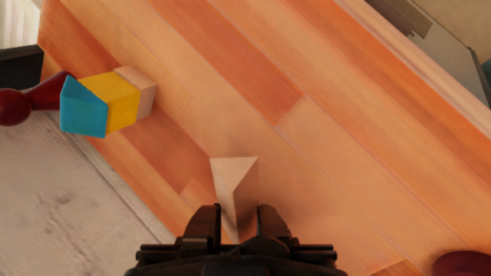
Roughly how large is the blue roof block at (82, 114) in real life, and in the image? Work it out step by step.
Actual size ≈ 3.1 cm
Opposite edges: (79, 134), (87, 88)
Size in pixels = √((87 - 79)² + (134 - 88)²) = 47 px
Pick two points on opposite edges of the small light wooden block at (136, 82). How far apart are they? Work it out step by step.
Actual size ≈ 3.9 cm
Opposite edges: (129, 65), (150, 112)
Size in pixels = √((150 - 129)² + (112 - 65)²) = 51 px
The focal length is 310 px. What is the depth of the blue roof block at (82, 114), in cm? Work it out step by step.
Distance from the camera = focal length · actual size / size in pixels = 310 · 3.1 / 47 = 20.4 cm
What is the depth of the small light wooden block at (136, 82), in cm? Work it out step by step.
Distance from the camera = focal length · actual size / size in pixels = 310 · 3.9 / 51 = 23.7 cm
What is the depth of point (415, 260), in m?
0.179
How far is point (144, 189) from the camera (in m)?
0.295
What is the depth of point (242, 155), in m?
0.217
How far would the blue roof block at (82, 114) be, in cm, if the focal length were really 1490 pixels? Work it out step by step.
Distance from the camera = focal length · actual size / size in pixels = 1490 · 3.1 / 47 = 98.3 cm
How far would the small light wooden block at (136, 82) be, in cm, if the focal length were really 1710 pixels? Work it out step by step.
Distance from the camera = focal length · actual size / size in pixels = 1710 · 3.9 / 51 = 130.8 cm
